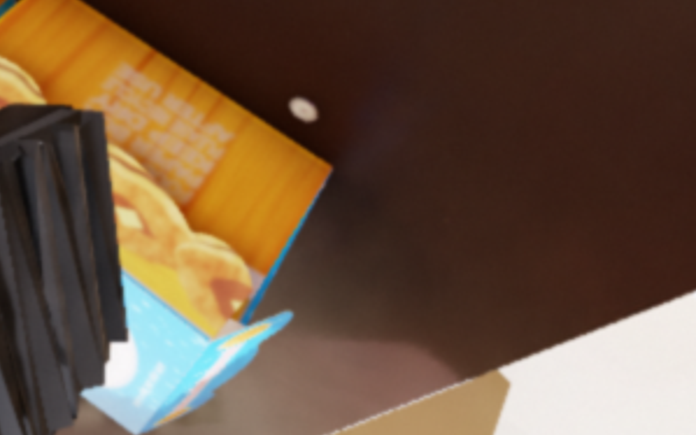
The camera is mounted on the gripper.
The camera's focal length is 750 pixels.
[request] How far into the scene is the spot at (17, 226), counting from the camera, in centimetres? Tell me briefly.
[reply] It's 6.8 cm away.
[request] How far is the spot at (289, 196) from where the picture was taken, in centimetres? Tell me briefly.
[reply] It's about 27.0 cm away.
[request] Work out whether the spot at (301, 205) or the spot at (80, 180) is the more distant one. Tell me briefly.
[reply] Farther: the spot at (301, 205)
[request] What's the depth of the spot at (129, 212) in this frame, in centimetres? Tell me briefly.
[reply] Roughly 24.0 cm from the viewpoint.
[request] What's the distance from my viewpoint to the spot at (75, 94), in centimetres? Tell me briefly.
[reply] Maybe 25.6 cm.
[request] Give me the depth of the spot at (110, 224). [centimetres] Tell me briefly.
[reply] 8.7 cm from the camera.
